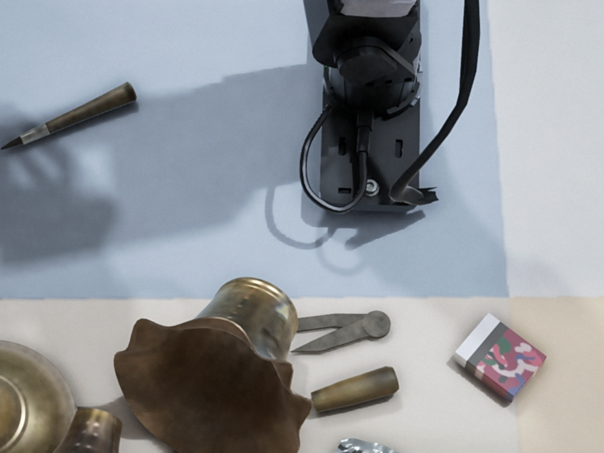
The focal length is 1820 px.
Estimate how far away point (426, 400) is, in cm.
123.6
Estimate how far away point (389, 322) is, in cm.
125.4
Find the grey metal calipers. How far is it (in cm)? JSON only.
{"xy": [365, 324], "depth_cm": 125.3}
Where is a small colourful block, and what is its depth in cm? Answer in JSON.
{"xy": [506, 369], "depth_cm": 123.2}
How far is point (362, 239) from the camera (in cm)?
128.6
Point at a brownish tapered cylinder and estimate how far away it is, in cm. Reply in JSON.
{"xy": [328, 396], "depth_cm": 121.8}
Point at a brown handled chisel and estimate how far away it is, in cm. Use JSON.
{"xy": [84, 111], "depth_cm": 131.2}
